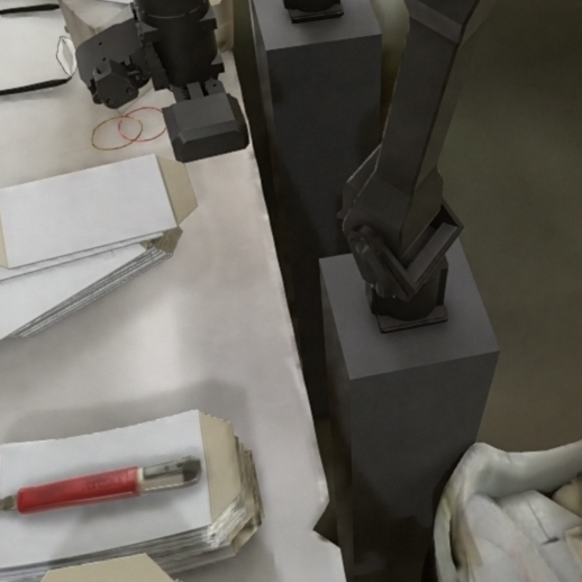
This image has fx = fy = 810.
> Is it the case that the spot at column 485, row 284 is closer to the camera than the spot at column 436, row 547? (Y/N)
N
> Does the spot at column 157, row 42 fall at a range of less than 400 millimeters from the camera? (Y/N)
N
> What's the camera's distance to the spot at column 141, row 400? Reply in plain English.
Somewhere near 714 millimeters.
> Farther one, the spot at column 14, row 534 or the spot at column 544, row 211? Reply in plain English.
The spot at column 544, row 211 is the farther one.
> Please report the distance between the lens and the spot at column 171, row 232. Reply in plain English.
Estimated at 816 millimeters.
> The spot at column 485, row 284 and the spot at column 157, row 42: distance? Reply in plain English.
Around 1379 millimeters, point to point.
